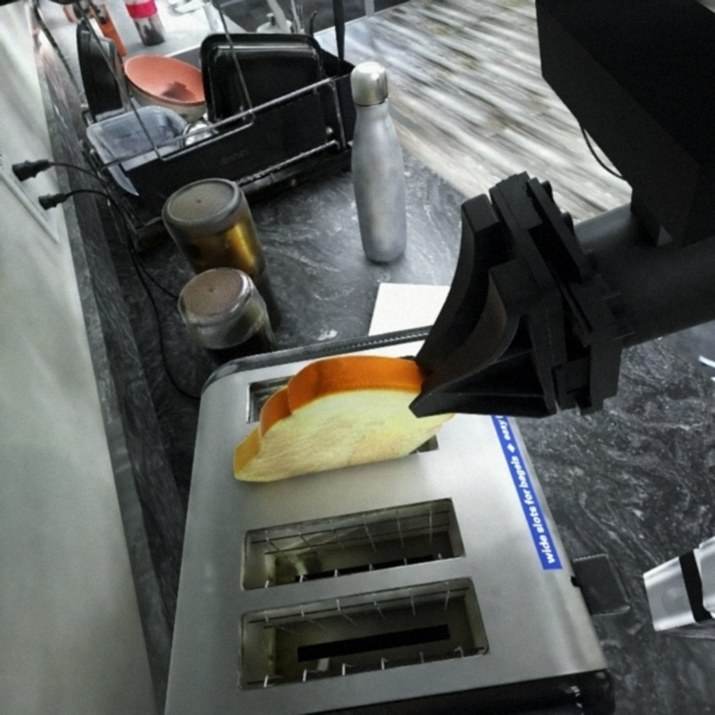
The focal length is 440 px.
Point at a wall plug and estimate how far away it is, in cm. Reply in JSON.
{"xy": [27, 166], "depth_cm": 54.0}
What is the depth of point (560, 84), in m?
0.142
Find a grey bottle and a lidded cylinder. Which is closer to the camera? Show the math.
Grey bottle: pixel (367, 163), depth ~ 55.7 cm
Lidded cylinder: pixel (212, 297), depth ~ 43.2 cm
Compare the depths: 43.2 < 55.7
Closer: lidded cylinder
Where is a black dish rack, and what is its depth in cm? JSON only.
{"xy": [301, 141], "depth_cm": 76.8}
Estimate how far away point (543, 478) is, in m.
0.461
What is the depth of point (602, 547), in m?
0.415
